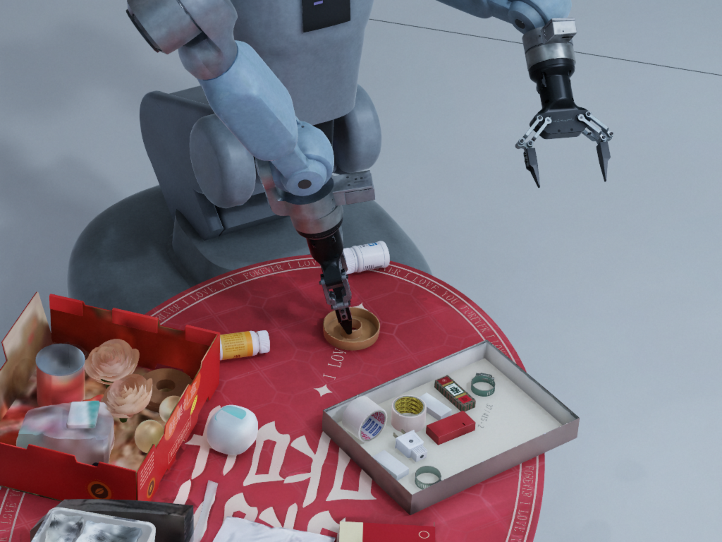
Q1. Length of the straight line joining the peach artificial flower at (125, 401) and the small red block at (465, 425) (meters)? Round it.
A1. About 0.5 meters, straight-line.

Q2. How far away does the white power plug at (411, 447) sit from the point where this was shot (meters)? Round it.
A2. Close to 3.6 meters.

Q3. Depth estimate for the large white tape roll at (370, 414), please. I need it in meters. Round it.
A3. The large white tape roll at (370, 414) sits about 3.6 meters away.

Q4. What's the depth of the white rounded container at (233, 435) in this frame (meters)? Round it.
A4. 3.5 meters, roughly.

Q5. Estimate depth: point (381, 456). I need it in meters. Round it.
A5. Close to 3.5 meters.

